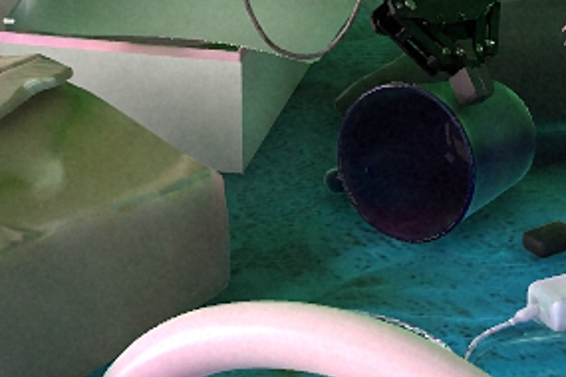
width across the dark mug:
0.12 m.
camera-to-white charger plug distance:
1.67 m.
